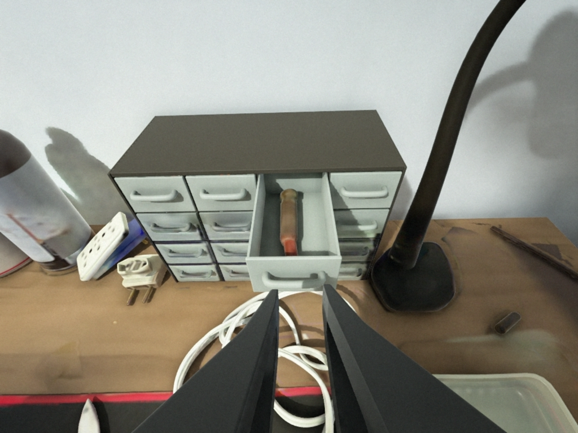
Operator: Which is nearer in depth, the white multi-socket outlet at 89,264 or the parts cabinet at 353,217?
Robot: The parts cabinet
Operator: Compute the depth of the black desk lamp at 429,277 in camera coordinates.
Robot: Approximately 0.280 m
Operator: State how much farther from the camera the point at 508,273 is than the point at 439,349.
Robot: Approximately 0.055 m
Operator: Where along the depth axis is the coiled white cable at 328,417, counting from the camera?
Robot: Approximately 0.190 m
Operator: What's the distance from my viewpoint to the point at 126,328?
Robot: Approximately 0.269 m
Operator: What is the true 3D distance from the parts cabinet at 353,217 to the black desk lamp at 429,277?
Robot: Approximately 0.129 m
